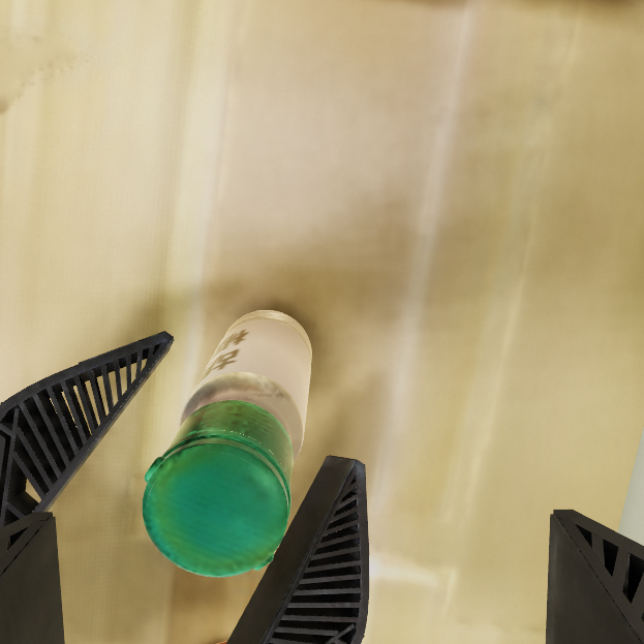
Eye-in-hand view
Query: Pixel (267,439) and pixel (326,464): which one is nearer to the camera?
Result: pixel (267,439)
Query: Tell me the distance between the camera and pixel (367,544).
Result: around 17.4 cm
Query: In the actual world, pixel (344,598) is how far from pixel (211,397)?
Result: around 6.6 cm
Query: Say how far pixel (284,407) is from pixel (267,439).
Result: around 2.3 cm
Query: Find the depth of pixel (211,397).
Result: around 17.1 cm
